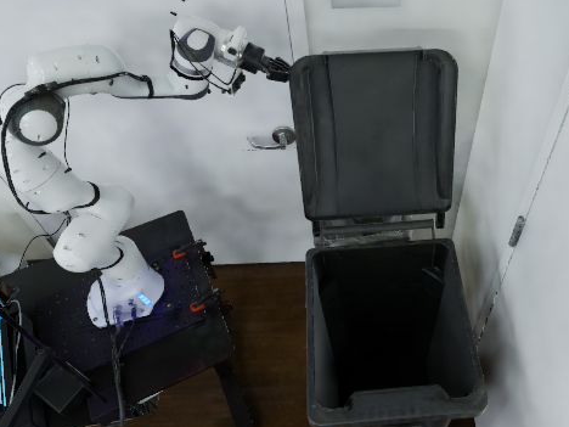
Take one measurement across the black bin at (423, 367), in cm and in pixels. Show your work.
Actual span ≈ 47.0 cm
Edges: (305, 260), (455, 252)
Apparent span = √((455 − 305)² + (260 − 252)²) = 150 px
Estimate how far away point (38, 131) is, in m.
1.09
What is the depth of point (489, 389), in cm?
186.7
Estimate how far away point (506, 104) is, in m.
1.57
